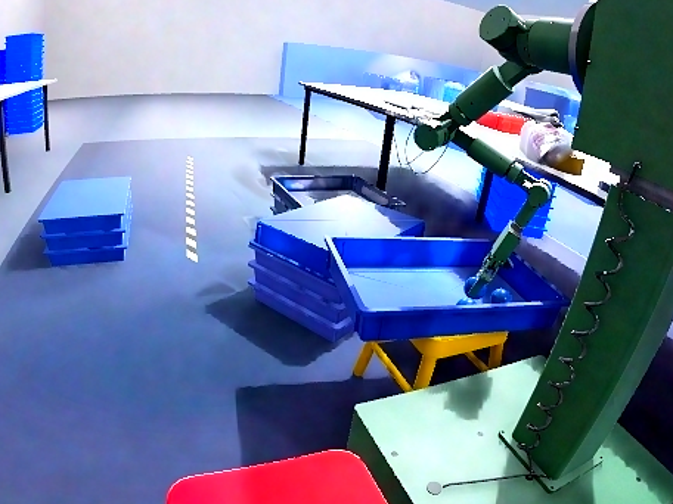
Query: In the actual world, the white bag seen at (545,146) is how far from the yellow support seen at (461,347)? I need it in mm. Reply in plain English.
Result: They're about 677 mm apart.
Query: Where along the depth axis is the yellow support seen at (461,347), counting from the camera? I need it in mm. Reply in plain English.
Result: Depth: 1085 mm.
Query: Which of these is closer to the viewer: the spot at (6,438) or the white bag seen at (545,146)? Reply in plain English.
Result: That's the spot at (6,438).
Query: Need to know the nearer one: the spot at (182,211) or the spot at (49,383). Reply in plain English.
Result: Looks like the spot at (49,383).
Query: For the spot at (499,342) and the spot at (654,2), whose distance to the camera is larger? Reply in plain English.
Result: The spot at (499,342) is the more distant one.
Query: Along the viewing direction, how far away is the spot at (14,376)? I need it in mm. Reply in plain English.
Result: Looks like 1126 mm.
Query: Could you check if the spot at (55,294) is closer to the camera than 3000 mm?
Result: Yep
